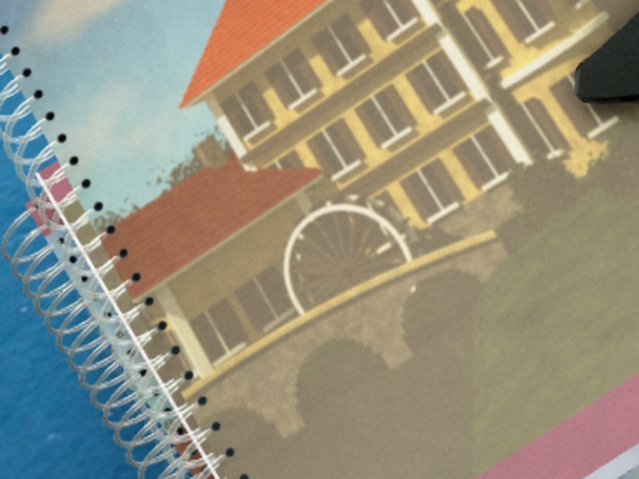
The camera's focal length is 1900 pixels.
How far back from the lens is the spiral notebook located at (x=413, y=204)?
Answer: Approx. 64.1 cm
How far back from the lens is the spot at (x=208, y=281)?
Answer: Approx. 65.7 cm
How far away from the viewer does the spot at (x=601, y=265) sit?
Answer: Approx. 61.4 cm
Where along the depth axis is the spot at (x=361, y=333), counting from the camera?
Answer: Approx. 63.4 cm
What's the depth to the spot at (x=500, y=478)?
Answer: Approx. 60.6 cm
